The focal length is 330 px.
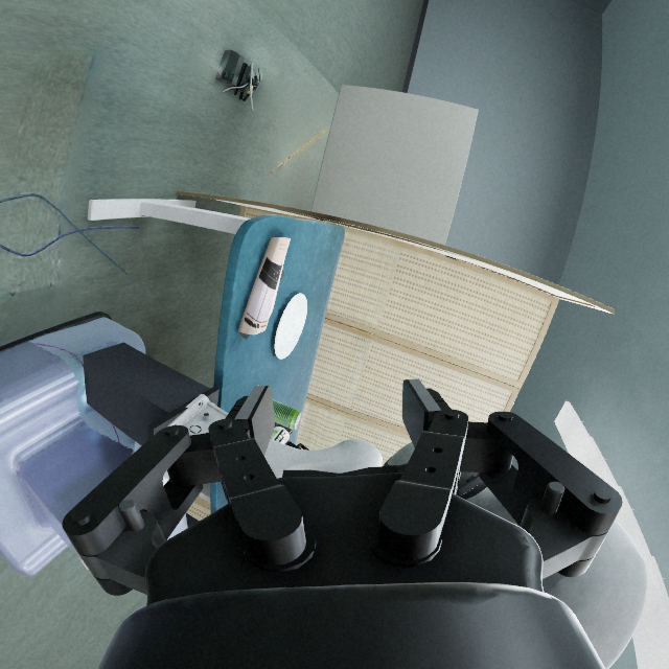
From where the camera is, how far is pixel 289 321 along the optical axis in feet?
3.226

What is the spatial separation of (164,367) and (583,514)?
32.12 inches

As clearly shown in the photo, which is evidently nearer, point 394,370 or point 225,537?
point 225,537

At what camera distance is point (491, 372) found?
1514 mm

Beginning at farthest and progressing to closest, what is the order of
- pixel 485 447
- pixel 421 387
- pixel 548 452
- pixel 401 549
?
pixel 421 387
pixel 485 447
pixel 548 452
pixel 401 549

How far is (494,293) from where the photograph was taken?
140.2 centimetres

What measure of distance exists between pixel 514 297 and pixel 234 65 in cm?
168.5

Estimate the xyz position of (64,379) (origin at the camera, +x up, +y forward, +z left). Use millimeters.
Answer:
(-109, 601, 651)

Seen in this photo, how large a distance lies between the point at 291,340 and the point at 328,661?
103.5cm

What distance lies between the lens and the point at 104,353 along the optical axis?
681 mm

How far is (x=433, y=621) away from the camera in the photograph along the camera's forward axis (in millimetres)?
19

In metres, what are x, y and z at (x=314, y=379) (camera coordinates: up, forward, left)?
(-0.255, 1.835, 0.114)

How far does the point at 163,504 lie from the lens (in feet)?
0.265

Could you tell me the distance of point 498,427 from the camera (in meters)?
0.095

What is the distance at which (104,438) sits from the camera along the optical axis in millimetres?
672

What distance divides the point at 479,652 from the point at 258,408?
117 mm

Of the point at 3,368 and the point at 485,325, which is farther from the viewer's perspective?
the point at 485,325
